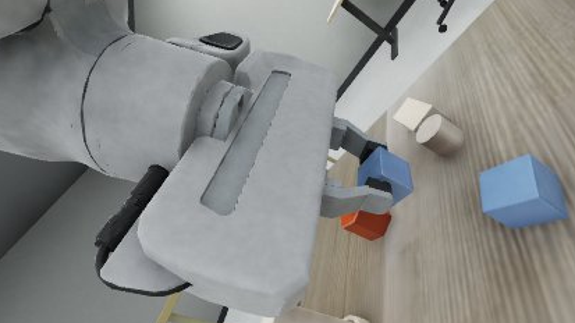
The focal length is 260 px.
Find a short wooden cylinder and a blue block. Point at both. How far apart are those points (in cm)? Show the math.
Short wooden cylinder: pixel (432, 134), depth ≈ 22.4 cm
Blue block: pixel (400, 170), depth ≈ 17.9 cm
Difference across the image ≈ 5.2 cm
Depth difference = 22.4 - 17.9 = 4.5 cm
Total distance = √(difference across the image² + depth difference²) = √(5.2² + 4.5²) = 6.9 cm
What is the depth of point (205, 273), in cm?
9.8
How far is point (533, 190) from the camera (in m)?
0.131
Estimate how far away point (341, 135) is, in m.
0.196
